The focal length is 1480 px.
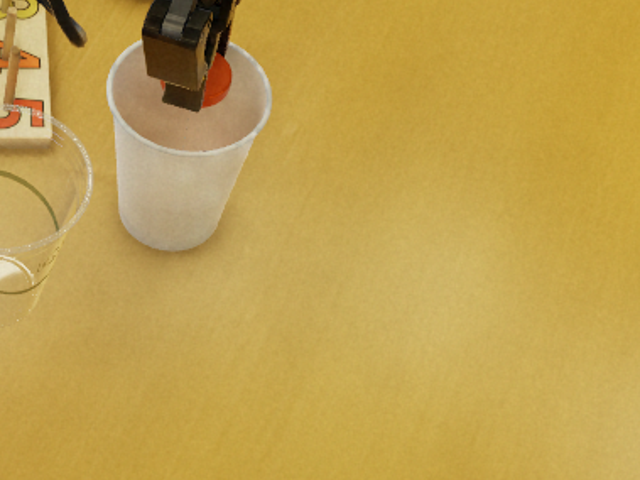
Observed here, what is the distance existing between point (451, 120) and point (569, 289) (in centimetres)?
13.5

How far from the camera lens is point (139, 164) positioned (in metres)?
0.79

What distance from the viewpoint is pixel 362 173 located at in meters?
0.92

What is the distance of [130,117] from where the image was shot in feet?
2.74

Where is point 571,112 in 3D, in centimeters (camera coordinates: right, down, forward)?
(16.0, -8.3, 97.9)

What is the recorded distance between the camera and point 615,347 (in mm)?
877

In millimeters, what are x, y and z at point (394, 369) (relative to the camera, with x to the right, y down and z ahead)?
(40, 71, 840)

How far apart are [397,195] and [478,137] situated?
0.247 feet

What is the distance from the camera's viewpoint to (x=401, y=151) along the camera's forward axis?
0.93 metres

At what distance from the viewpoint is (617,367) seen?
0.87m

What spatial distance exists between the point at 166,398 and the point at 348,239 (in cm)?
15.7

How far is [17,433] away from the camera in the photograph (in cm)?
77.2

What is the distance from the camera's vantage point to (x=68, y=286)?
32.68 inches

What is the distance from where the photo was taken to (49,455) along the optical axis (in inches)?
30.24

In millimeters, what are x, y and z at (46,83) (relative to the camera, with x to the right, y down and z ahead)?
(-168, -96, 899)
